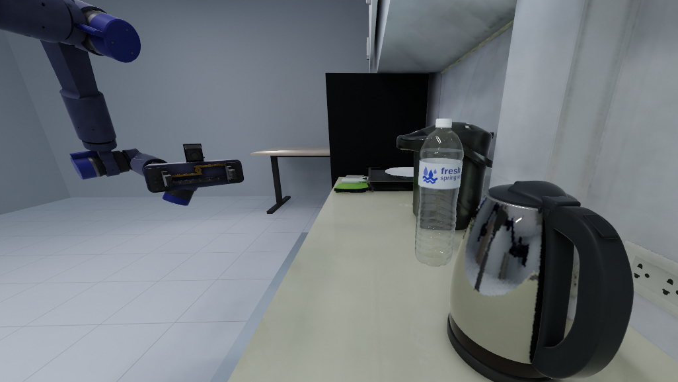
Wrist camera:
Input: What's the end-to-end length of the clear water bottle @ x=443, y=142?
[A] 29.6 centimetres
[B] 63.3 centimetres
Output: [A] 29.6 centimetres
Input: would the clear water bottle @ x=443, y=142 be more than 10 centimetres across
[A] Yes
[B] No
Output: [B] No
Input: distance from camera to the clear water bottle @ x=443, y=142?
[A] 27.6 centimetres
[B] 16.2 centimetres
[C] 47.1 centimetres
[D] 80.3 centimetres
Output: [C] 47.1 centimetres
